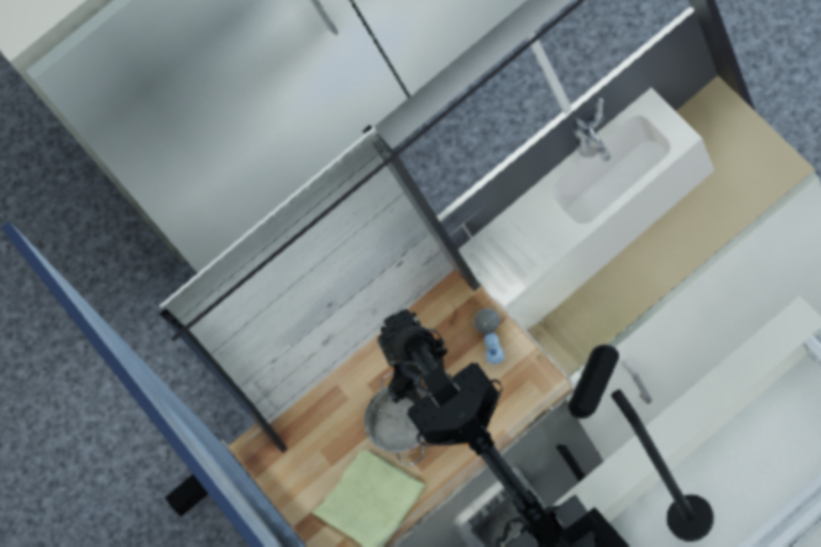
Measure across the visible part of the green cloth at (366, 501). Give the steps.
Physical size ≈ 10.8 cm
Edges: (345, 534), (391, 464)
Size in pixels = √((391 − 345)² + (534 − 464)²) = 84 px
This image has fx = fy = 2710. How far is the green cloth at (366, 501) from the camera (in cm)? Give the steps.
Depth = focal length × physical size / size in pixels = 2710 × 10.8 / 84 = 348.4 cm
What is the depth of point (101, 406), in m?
4.28
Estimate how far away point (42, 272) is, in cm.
343.2
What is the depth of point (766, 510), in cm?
340.8
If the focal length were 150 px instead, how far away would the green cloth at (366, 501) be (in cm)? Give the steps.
Depth = focal length × physical size / size in pixels = 150 × 10.8 / 84 = 19.3 cm
